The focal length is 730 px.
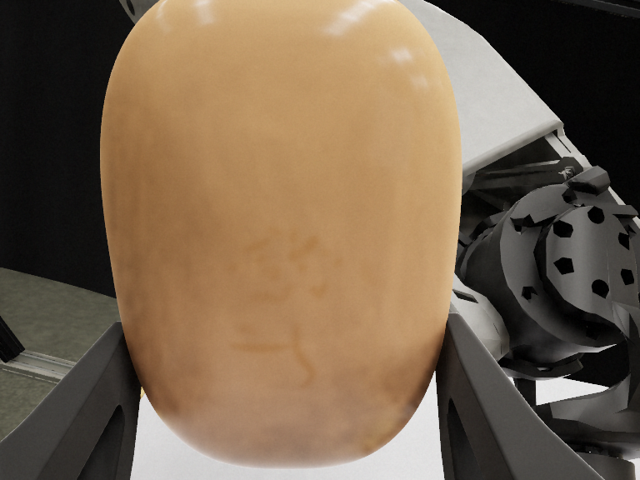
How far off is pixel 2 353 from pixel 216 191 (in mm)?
1646

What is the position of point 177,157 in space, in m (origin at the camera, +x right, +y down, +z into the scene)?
(-0.020, -0.012, 0.103)

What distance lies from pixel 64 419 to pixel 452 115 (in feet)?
0.234

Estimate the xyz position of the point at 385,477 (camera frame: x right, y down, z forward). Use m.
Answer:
(0.048, 0.173, 0.529)

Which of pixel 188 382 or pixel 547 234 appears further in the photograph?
pixel 547 234

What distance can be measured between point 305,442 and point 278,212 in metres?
0.046

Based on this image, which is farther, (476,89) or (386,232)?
(476,89)

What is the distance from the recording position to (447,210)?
112mm

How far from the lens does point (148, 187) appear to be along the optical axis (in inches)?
4.19

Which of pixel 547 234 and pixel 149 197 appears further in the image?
pixel 547 234

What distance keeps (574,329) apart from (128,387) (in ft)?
0.553

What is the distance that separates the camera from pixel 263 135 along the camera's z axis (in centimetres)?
10.1

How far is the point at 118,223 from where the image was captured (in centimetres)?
11.2

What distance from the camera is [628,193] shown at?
5.720 feet

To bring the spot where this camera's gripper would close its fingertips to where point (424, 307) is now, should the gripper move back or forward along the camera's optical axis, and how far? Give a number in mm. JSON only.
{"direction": "back", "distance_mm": 18}

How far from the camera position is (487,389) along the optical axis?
0.346 ft

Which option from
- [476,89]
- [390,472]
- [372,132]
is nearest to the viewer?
[372,132]

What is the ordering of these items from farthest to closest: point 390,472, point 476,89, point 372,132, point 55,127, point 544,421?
point 55,127, point 390,472, point 476,89, point 544,421, point 372,132

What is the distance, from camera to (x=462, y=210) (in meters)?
0.355

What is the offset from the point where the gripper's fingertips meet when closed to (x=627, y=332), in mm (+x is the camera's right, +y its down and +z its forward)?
(107, 11, 101)

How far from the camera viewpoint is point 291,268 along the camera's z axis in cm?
10.9

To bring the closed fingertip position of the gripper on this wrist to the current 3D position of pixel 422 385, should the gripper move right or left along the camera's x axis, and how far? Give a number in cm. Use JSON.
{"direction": "right", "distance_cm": 2.4}

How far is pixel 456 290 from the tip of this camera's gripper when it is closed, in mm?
137

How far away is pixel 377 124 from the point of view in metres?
0.102

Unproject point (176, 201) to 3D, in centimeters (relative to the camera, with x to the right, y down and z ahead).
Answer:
(-2.1, -0.6, 10.6)

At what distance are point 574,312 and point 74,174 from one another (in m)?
1.870

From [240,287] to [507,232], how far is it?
0.541ft
